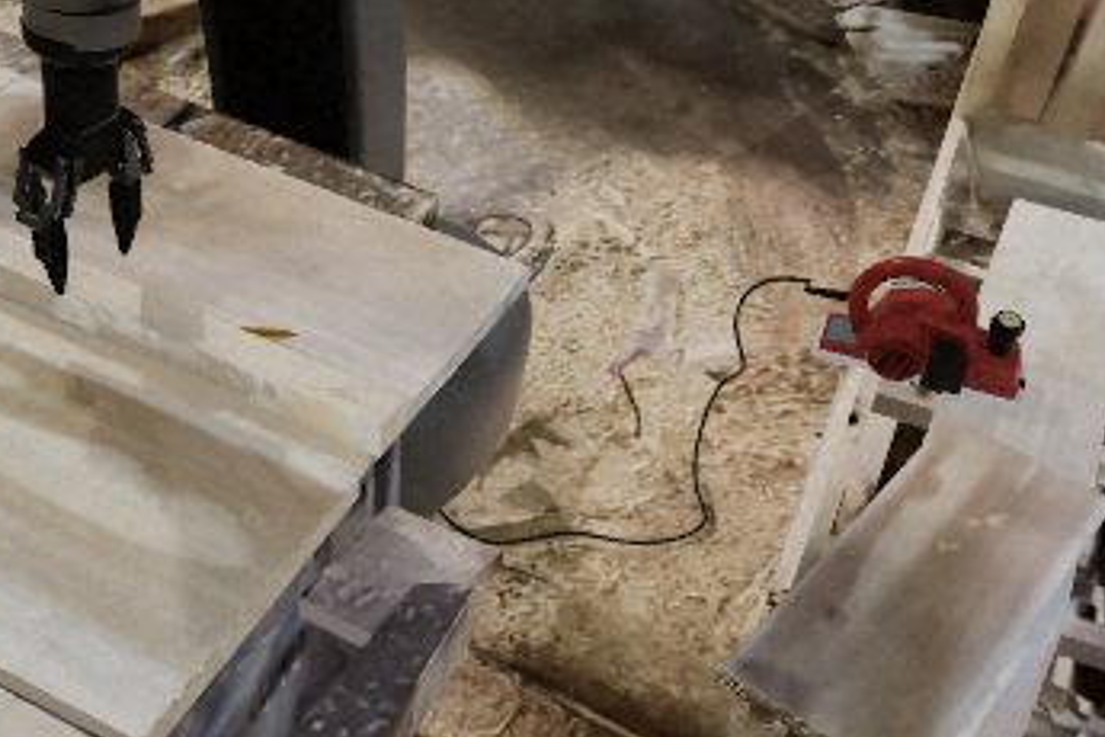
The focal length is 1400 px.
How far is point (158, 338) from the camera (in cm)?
101.2
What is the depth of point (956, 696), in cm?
141.2
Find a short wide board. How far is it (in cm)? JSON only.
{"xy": [940, 604], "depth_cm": 150.4}
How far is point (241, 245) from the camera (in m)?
1.136
